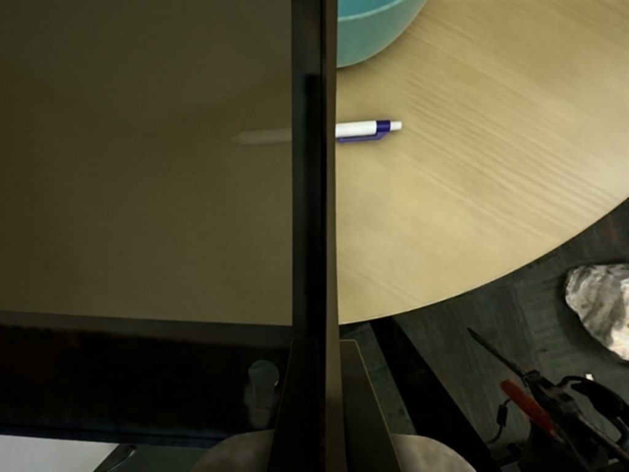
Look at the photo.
Input: Does the white pen @ (359, 129) lie beyond 340 millimeters of the camera? Answer yes or no.
Output: no
Input: i need the depth for pixel (583, 389)
[millimetres] Tell me briefly.
Output: Around 334 millimeters.
Input: Tell me how far into the scene pixel (359, 316) sits, measured from the camera. [millimetres] Tell me briefly.
Output: 193 millimeters from the camera.
Input: What's the camera depth reading for pixel (434, 137) (millimetres)? Answer in a sentence.
Output: That's 181 millimeters.
Input: Which is further into the scene, pixel (469, 34) or pixel (614, 226)? Answer in a sentence.
Output: The more distant is pixel (614, 226).
